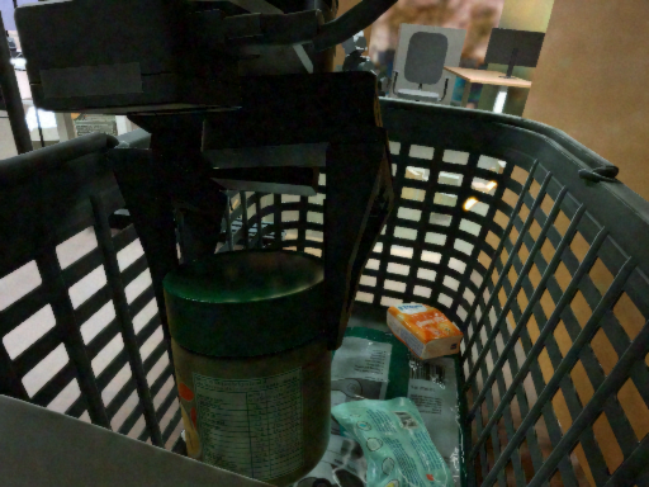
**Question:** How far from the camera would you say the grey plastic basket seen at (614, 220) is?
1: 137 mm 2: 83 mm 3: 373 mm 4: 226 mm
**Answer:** 4

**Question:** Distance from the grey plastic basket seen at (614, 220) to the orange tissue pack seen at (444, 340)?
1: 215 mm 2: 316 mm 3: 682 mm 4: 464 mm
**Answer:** 1

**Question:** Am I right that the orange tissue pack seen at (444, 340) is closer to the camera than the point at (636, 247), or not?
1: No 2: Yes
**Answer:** 1

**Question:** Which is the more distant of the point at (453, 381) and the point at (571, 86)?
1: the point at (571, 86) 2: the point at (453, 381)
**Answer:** 1

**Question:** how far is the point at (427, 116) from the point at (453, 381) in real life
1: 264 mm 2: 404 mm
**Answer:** 1

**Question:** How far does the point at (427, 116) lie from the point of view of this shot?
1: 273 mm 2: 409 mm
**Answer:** 2

